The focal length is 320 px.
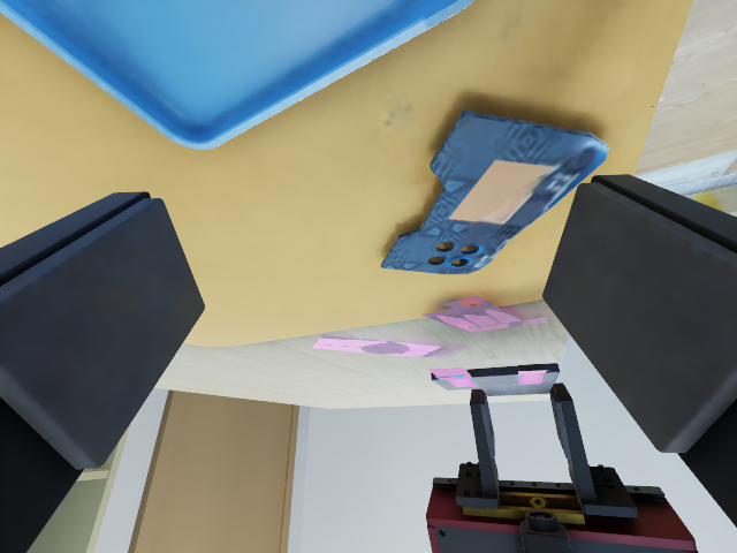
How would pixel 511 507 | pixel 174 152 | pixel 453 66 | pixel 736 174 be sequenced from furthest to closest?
1. pixel 736 174
2. pixel 511 507
3. pixel 174 152
4. pixel 453 66

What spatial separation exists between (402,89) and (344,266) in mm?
87

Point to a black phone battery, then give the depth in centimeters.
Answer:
(541, 375), 16.7 centimeters

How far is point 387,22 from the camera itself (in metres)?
0.056

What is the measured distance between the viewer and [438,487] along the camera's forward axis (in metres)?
0.252

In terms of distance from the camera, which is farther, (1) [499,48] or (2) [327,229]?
(2) [327,229]

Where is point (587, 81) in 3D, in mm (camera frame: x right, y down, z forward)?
(48, -43, 71)

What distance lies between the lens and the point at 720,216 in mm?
43

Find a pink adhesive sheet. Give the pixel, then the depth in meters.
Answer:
(355, 342), 0.271 meters

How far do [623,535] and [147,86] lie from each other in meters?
0.293

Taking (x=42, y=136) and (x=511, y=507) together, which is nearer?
(x=42, y=136)

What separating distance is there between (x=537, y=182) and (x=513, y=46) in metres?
0.038

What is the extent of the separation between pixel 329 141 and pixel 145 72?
0.133 feet

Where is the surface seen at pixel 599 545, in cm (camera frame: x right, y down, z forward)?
(13.6, 15.8, 19.0)

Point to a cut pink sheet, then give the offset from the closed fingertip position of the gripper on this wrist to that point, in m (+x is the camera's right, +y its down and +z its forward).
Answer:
(487, 320), offset (0.079, 0.035, 0.148)

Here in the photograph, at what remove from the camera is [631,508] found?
186 mm

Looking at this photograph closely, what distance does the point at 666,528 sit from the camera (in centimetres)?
18.4

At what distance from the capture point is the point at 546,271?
0.155 m

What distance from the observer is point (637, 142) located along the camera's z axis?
0.283ft

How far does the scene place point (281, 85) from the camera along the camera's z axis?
0.216ft
